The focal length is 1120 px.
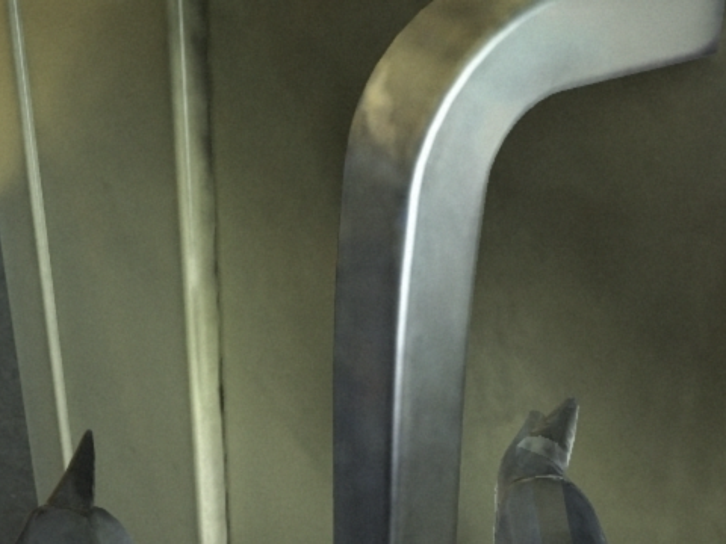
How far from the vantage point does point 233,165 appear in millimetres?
176

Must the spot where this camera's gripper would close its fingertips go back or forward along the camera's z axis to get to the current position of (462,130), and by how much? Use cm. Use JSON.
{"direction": "back", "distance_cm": 2.1}

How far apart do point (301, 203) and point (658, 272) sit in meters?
0.067

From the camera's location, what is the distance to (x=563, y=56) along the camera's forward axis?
3.27 inches

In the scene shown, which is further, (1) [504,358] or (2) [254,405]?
(2) [254,405]

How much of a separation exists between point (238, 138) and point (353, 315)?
89 millimetres

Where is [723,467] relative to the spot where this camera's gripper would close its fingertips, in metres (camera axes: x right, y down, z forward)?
(0.036, -0.002, 0.002)

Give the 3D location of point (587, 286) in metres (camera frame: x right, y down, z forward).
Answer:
(0.022, 0.001, 0.113)

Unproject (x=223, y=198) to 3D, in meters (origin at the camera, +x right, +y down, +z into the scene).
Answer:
(-0.023, -0.012, 0.183)

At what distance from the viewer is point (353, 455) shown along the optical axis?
0.309ft

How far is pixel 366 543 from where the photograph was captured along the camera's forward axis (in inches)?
3.77

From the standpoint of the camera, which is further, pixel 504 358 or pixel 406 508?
pixel 504 358

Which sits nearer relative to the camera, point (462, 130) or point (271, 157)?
point (462, 130)

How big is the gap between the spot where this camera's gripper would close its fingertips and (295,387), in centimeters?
7.6

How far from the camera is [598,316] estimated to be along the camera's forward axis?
0.113 meters

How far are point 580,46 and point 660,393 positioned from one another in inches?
1.55

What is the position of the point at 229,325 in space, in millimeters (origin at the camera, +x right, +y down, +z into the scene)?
(-23, 9, 193)

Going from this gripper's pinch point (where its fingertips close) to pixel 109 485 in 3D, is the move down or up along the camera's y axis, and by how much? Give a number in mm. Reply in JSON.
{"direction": "down", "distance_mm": 32}

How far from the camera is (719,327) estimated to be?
100 millimetres

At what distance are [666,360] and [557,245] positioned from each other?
0.017 m

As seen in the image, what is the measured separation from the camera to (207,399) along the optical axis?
0.206 metres

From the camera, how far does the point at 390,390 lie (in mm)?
87

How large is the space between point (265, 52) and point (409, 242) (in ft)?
0.277

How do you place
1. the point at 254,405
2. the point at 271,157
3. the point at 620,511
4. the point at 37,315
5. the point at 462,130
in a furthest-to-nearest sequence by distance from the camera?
the point at 37,315, the point at 254,405, the point at 271,157, the point at 620,511, the point at 462,130

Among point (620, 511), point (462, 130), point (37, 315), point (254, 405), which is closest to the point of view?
point (462, 130)

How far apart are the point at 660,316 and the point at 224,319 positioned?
0.338 ft

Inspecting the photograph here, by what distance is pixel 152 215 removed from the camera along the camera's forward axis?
20.1 centimetres
